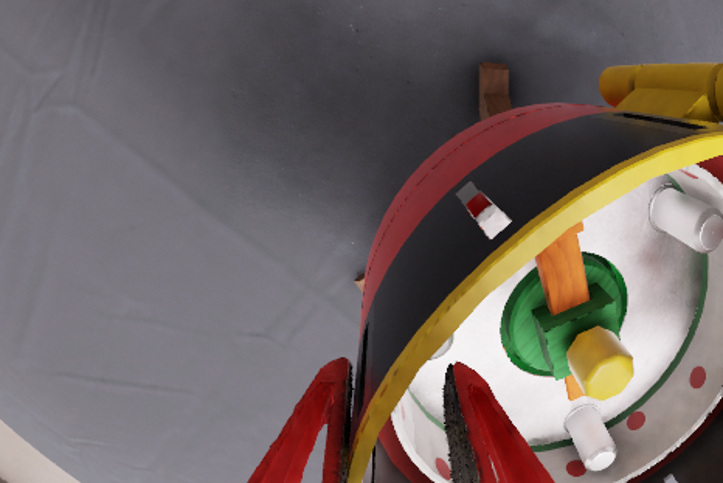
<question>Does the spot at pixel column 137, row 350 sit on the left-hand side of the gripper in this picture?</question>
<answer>yes</answer>
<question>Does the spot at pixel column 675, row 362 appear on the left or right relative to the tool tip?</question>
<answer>Measured against the claw, the spot at pixel column 675, row 362 lies right.</answer>
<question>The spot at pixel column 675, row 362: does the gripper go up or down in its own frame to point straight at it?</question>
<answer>In the gripper frame, pointing straight at the spot at pixel column 675, row 362 requires the gripper to move down.</answer>
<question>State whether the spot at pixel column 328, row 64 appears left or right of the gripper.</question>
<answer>The side of the gripper that the spot at pixel column 328, row 64 is on is the left.</answer>
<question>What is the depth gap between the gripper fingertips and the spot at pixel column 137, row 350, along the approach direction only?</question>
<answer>Counting only the direction the gripper points, the spot at pixel column 137, row 350 is ahead of the jaw tips by 16.7 centimetres.</answer>
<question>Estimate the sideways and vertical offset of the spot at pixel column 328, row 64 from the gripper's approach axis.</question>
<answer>The sideways and vertical offset from the gripper's axis to the spot at pixel column 328, row 64 is 3.6 centimetres left and 8.8 centimetres up.</answer>
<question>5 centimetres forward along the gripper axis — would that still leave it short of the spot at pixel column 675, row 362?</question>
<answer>no</answer>
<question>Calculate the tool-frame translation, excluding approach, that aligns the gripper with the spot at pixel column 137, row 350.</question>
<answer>To center the spot at pixel column 137, row 350 on the tool axis, the gripper moves 20.5 centimetres left and 11.8 centimetres down.</answer>
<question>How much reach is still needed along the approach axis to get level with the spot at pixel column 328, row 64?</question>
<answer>The axial distance from the jaws to the spot at pixel column 328, row 64 is 17.0 centimetres.</answer>
